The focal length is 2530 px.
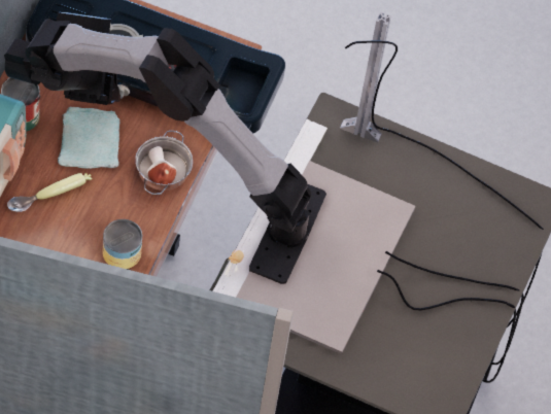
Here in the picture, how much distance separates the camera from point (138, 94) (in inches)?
174.40

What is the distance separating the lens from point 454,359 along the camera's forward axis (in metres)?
4.236

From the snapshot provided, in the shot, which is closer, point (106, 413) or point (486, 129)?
point (106, 413)

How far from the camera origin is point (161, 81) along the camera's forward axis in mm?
4043

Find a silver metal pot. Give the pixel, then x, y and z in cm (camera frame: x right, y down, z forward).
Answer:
(180, 150), at (-16.4, -9.7, 438.3)

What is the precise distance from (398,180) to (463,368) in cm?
37.8

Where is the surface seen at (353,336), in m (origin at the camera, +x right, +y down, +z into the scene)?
(0.131, 0.217, 4.244)

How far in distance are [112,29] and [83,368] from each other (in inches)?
23.81

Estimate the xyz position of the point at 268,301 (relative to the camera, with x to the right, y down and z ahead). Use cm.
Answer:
(-1.2, 15.8, 425.4)

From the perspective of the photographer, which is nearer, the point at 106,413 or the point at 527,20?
the point at 106,413

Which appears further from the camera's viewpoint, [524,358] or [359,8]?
[359,8]

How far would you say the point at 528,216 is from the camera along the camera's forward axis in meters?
4.387

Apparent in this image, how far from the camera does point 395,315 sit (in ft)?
14.014

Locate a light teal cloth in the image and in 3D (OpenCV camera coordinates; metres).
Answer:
(99, 143), at (-0.305, -0.110, 4.381)

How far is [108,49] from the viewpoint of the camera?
4.098 m

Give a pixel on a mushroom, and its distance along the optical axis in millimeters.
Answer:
(161,172), 4320 millimeters

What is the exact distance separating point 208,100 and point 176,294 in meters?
0.324

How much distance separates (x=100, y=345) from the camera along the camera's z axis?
425.0 cm

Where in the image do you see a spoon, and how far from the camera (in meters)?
(21, 201), 4.318 meters

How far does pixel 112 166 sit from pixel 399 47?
123.2 centimetres

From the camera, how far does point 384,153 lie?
4438mm
